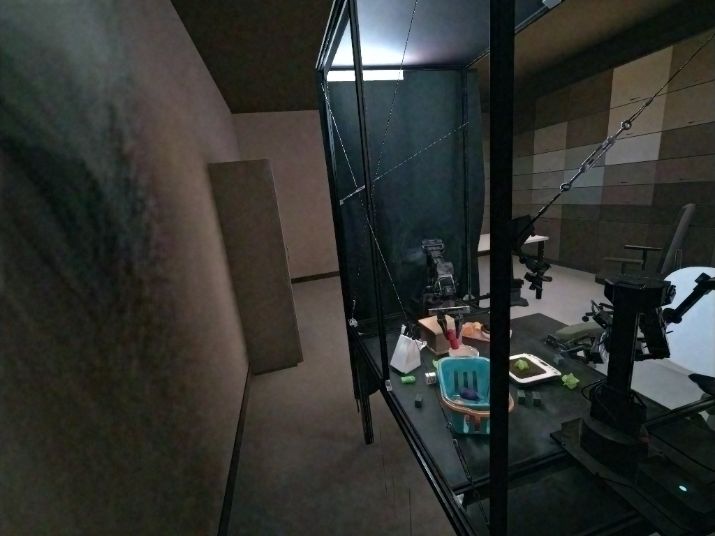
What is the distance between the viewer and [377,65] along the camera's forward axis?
141.3 cm

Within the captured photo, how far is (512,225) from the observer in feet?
1.274

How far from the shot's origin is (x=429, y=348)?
133.4 centimetres

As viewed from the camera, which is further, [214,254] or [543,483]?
[214,254]

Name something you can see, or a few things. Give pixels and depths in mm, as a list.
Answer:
- blue basket (447, 381): 1032 mm
- white toy stove (528, 377): 1042 mm

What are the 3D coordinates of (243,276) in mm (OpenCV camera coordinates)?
(-929, 65, 2422)

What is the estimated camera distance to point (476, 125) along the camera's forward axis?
1.645 metres

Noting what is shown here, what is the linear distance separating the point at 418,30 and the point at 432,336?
1224 mm

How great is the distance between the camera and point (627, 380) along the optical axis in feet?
2.222

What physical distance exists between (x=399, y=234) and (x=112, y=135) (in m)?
1.281

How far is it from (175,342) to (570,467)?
136.0cm

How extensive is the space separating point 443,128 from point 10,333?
172.6 centimetres

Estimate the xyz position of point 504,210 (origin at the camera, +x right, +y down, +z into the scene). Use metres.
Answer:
(0.200, -0.078, 0.405)

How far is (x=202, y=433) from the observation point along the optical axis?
131.9 cm

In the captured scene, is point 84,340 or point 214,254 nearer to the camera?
point 84,340

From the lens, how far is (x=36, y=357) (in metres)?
0.567

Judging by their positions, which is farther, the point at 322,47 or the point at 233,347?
the point at 233,347

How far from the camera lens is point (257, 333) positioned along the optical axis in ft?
8.372
